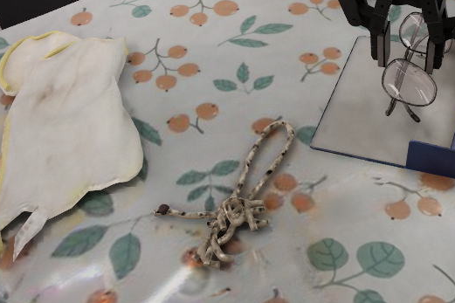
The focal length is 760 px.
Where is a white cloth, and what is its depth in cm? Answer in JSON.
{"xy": [72, 154], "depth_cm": 65.3}
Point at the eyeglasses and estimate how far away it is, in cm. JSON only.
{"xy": [415, 87], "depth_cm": 63.5}
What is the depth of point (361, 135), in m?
0.671
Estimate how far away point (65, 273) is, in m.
0.589
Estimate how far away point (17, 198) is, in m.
0.627
